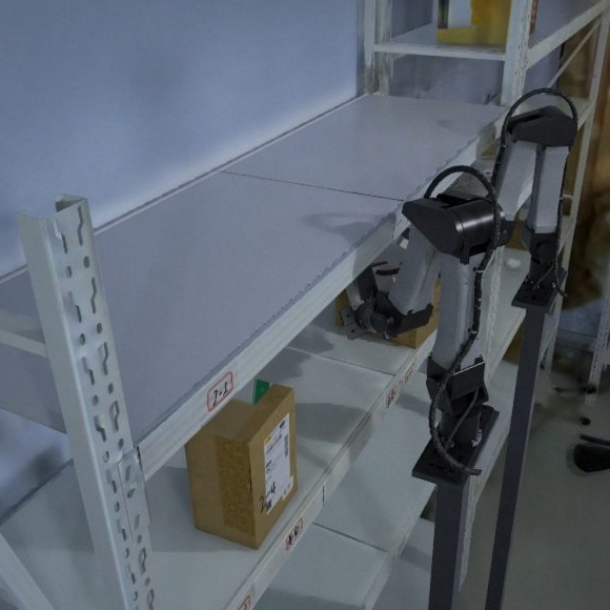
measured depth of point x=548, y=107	1493 mm
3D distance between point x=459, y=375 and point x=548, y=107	709 mm
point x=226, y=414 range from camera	968 mm
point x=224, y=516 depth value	1003 mm
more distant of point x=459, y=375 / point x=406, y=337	point x=406, y=337
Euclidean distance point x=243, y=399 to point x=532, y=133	854 mm
